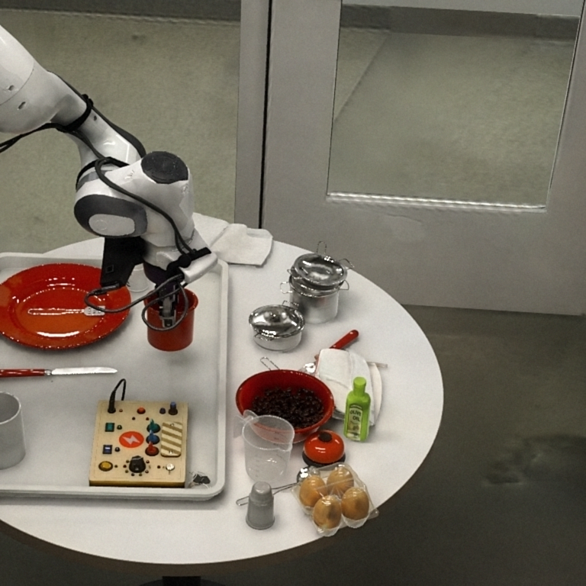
What depth does the camera see the green bottle at (359,420) at? In m, please. Tell me briefly.
Answer: The green bottle at (359,420) sits 2.37 m from the camera.
Estimate how far from the lens the point at (545,305) is. In m, please. Answer in a sentence.
Answer: The camera's distance to the point at (545,305) comes out to 3.94 m.
Where along the depth axis is the grey shaker at (265,519), counting from the camera? In m, please. Answer in a sentence.
Answer: The depth at the grey shaker at (265,519) is 2.21 m.
How long would a straight line from the grey shaker at (265,519) to the green bottle at (359,420) be? In m, please. Answer in a sentence.
Answer: From the grey shaker at (265,519) to the green bottle at (359,420) it is 0.26 m.
Which of the two, the tall steel pot at (317,315) or the point at (101,542), is further from the camera? Answer in a sentence.
Answer: Depth comparison of the tall steel pot at (317,315) and the point at (101,542): the farther is the tall steel pot at (317,315).
what is distance of the point at (362,327) to the camera
In m, please. Answer in a sentence.
Answer: The camera sees the point at (362,327) at a depth of 2.66 m.
what is distance of the point at (500,505) to the camera
In m, please. Answer in a sentence.
Answer: Along the camera's viewing axis, the point at (500,505) is 3.35 m out.
